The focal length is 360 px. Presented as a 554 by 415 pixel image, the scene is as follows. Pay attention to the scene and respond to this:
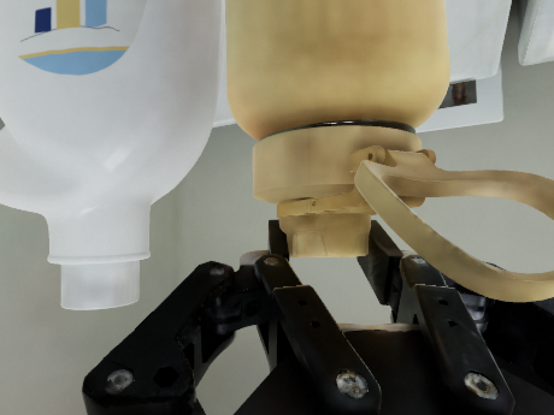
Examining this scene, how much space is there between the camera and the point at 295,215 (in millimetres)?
147

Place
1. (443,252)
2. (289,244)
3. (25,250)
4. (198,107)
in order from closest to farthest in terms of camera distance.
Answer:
(443,252)
(289,244)
(198,107)
(25,250)

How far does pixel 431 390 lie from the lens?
0.264 ft

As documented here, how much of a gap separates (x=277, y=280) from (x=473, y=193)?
65mm

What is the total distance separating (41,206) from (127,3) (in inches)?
4.65

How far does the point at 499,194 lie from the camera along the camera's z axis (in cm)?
11.2

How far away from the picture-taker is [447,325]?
90 mm

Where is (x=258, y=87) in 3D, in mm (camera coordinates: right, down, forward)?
(-7, -43, 128)

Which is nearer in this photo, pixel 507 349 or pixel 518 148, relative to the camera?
pixel 507 349

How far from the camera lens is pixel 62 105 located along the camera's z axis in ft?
0.596

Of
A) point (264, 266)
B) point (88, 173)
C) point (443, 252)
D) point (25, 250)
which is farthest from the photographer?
point (25, 250)

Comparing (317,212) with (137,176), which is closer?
(317,212)

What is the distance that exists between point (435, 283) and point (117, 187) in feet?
0.535

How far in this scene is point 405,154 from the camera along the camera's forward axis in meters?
0.115

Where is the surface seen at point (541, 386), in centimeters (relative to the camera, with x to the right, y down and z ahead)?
(7.4, 5.1, 10.8)

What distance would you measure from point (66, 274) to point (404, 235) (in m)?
0.202

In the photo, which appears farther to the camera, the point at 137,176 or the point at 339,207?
the point at 137,176

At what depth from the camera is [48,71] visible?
0.596 feet

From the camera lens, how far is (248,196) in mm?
998

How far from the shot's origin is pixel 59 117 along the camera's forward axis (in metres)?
0.182

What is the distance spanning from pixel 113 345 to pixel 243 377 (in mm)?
353

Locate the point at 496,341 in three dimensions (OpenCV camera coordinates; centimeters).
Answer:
(7.2, 4.4, 12.5)
